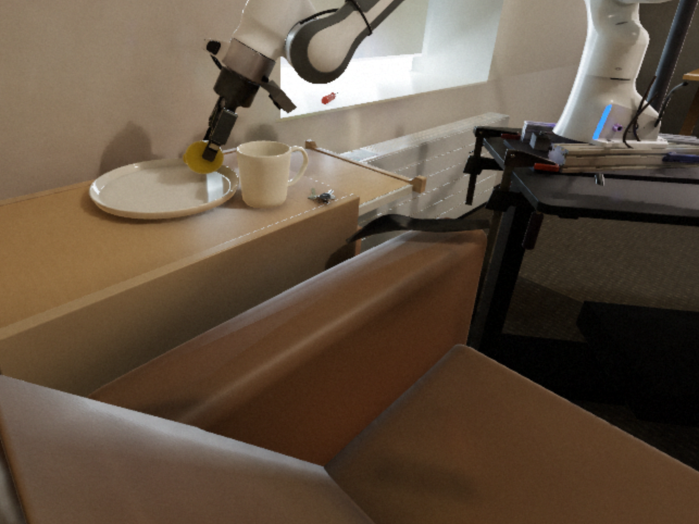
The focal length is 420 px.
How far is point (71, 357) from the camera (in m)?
0.499
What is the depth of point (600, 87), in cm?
90.9
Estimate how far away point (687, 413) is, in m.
1.058
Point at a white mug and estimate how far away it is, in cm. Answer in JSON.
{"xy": [258, 164], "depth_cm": 69.2}
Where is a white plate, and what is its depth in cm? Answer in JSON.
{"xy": [141, 198], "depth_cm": 74.3}
